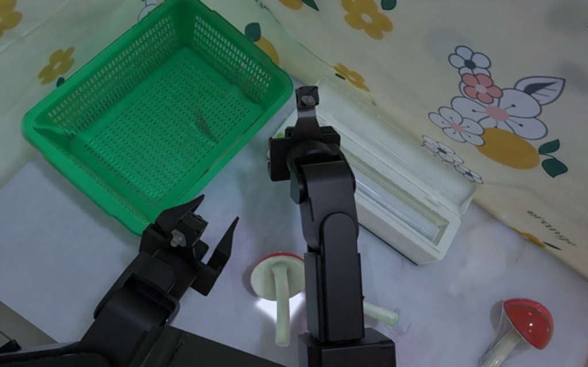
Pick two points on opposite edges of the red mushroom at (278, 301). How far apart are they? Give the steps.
Actual size ≈ 13.6 cm
Edge pixels: (276, 251), (280, 346)
Apparent size = √((280 − 276)² + (346 − 251)²) = 95 px
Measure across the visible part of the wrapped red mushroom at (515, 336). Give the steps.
Actual size ≈ 11.2 cm
Edge pixels: (515, 297), (515, 364)
Apparent size = 364 − 297 = 67 px
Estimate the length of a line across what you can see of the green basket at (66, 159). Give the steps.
Actual size ≈ 36.0 cm
Edge pixels: (76, 188), (237, 28)
Apparent size = √((237 − 76)² + (188 − 28)²) = 227 px
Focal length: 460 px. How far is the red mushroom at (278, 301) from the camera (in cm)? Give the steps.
Depth = focal length × actual size ÷ apparent size = 460 × 13.6 ÷ 95 = 65.9 cm
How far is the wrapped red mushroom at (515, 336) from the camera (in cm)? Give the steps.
Depth = focal length × actual size ÷ apparent size = 460 × 11.2 ÷ 67 = 76.9 cm
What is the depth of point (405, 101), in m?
0.675
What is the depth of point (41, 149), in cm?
65.5
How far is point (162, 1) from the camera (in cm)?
85.1
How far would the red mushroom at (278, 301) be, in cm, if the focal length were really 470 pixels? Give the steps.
Depth = focal length × actual size ÷ apparent size = 470 × 13.6 ÷ 95 = 67.3 cm
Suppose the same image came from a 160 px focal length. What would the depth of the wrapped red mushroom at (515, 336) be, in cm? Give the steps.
Depth = focal length × actual size ÷ apparent size = 160 × 11.2 ÷ 67 = 26.7 cm
